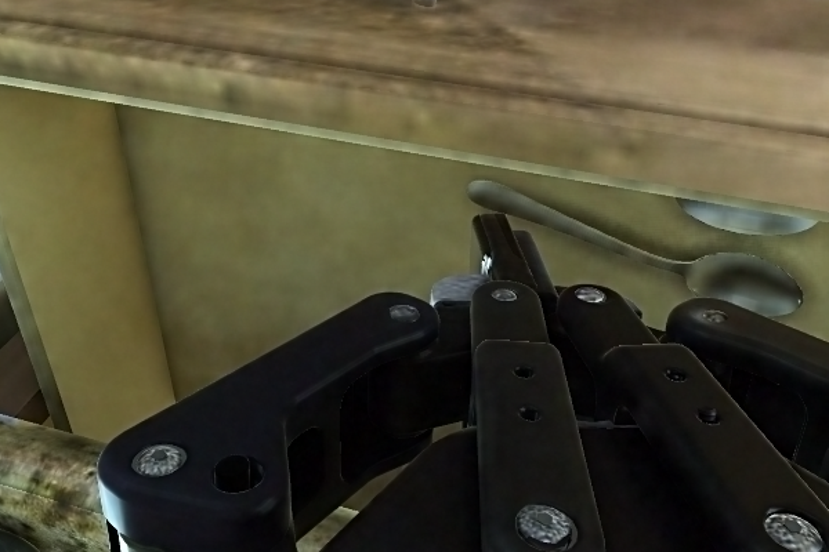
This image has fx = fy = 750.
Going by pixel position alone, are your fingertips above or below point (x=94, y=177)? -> Below
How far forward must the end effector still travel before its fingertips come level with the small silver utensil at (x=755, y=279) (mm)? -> Approximately 121 mm
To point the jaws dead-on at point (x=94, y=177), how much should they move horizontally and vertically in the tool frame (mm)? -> Left: 166 mm / down: 48 mm
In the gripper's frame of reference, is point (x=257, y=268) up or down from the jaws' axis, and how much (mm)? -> Down: 105 mm
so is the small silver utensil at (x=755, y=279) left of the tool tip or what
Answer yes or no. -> No
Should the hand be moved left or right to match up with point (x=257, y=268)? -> Left
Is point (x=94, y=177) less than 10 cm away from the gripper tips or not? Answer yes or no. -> No
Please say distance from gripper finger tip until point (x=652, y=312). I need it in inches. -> Approximately 7.7 in
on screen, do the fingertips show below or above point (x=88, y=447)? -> Above
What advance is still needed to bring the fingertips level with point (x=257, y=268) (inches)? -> Approximately 8.0 in
